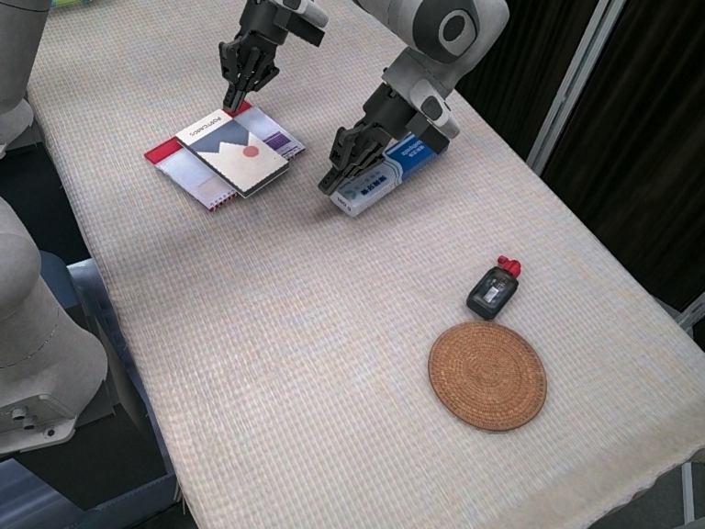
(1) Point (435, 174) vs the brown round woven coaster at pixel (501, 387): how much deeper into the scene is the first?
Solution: around 0.221 meters
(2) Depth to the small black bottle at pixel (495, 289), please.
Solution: around 0.849 meters
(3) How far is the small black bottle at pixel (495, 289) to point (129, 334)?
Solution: around 0.509 meters
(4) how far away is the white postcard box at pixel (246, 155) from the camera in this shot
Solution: around 0.965 meters
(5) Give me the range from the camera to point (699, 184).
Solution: around 1.342 meters
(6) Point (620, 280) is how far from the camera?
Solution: around 0.916 meters
